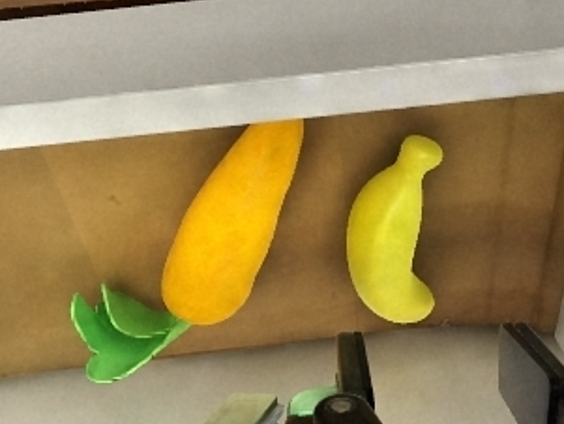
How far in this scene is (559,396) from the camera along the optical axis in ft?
0.412

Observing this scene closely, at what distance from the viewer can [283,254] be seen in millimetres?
285

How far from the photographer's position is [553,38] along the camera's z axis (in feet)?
0.568

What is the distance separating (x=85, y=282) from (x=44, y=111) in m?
0.135

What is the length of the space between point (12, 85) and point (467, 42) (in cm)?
13.5

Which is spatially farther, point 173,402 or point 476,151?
point 173,402

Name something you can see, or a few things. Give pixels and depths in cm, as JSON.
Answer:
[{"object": "toy banana", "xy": [377, 203], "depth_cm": 24.2}, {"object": "toy carrot", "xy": [207, 244], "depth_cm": 23.8}]

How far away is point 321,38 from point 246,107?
47 millimetres

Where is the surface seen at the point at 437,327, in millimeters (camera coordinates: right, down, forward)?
(83, 62, 318)

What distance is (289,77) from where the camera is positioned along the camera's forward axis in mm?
170

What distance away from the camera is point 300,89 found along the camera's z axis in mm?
171

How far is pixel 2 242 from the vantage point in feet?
0.922

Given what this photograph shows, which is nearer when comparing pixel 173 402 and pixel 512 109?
pixel 512 109

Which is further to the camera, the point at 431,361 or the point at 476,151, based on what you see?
the point at 431,361

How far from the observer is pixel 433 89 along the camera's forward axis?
0.170 meters

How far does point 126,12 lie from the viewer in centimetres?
29.4

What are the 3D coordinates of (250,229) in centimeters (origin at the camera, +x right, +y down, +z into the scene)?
(-1.2, 0.7, 23.8)

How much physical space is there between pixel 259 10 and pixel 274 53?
7.6 cm
